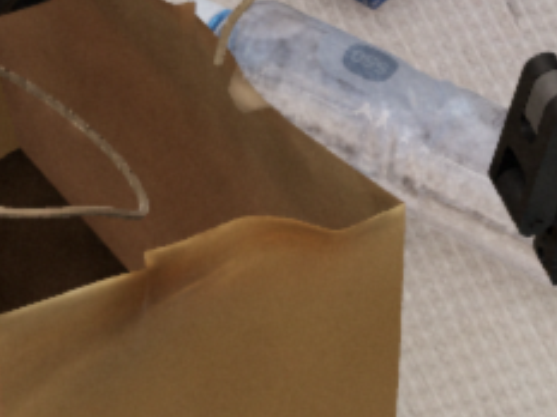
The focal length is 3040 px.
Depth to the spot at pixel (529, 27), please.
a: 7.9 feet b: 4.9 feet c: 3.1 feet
b: 4.9 feet

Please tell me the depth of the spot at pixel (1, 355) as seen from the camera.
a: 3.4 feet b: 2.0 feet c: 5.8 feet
a: 3.4 feet

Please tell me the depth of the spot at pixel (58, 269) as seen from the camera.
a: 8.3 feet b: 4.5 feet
b: 4.5 feet

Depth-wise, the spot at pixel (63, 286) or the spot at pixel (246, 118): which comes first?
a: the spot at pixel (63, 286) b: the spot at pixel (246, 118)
b: the spot at pixel (246, 118)

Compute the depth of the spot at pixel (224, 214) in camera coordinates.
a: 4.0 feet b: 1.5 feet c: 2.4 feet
a: 4.0 feet

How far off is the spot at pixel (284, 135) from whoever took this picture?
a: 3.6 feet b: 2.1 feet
a: 3.6 feet

